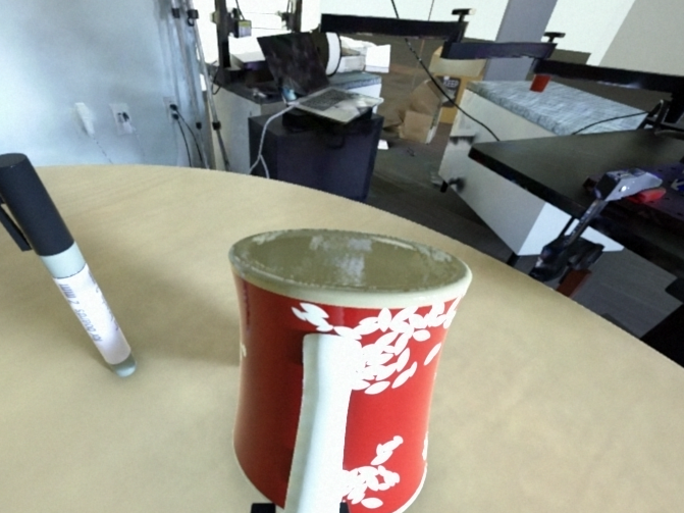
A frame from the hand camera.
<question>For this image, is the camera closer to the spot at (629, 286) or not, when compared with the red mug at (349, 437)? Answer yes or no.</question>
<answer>No.</answer>
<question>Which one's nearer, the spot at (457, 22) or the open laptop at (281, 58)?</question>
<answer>The spot at (457, 22).</answer>
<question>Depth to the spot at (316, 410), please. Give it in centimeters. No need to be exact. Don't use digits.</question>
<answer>Eight centimetres.</answer>
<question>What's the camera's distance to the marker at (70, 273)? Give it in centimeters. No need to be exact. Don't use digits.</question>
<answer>Twelve centimetres.</answer>
